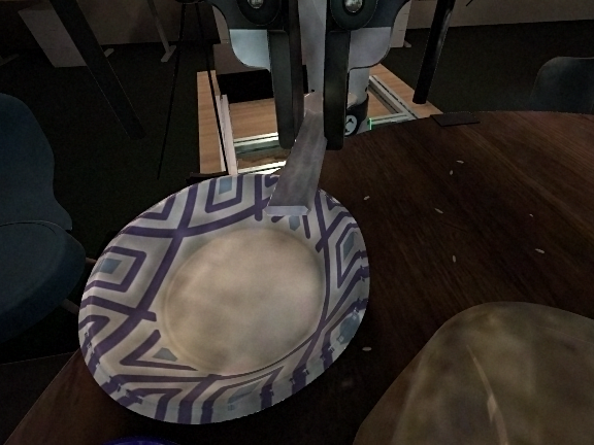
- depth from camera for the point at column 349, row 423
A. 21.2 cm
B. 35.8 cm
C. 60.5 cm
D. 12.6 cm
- D
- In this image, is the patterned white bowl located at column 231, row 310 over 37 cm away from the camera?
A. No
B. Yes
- A
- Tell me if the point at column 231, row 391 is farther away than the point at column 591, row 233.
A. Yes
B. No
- B
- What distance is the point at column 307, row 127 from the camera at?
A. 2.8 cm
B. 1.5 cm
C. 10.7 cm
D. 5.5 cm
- C
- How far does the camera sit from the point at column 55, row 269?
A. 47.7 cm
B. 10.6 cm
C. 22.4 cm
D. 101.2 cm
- D
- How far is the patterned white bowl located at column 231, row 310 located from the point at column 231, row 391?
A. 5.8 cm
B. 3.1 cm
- A
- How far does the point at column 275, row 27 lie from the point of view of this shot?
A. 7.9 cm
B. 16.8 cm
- A
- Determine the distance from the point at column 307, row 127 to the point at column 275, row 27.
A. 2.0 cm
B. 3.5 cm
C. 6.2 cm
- B
